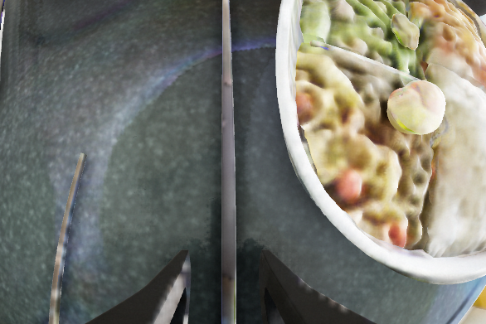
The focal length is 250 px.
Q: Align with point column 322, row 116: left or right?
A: Right
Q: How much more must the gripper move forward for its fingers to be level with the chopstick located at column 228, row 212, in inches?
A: 0.8 inches
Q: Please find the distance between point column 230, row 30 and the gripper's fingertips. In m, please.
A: 0.122 meters
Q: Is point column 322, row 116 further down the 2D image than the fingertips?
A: No
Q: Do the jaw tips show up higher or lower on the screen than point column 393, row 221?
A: Lower
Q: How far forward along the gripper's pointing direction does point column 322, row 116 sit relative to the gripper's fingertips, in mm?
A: 14 millimeters
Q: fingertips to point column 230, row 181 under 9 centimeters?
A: Yes
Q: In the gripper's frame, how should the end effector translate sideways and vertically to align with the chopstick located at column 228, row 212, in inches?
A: 0.1 inches to the right and 0.4 inches up
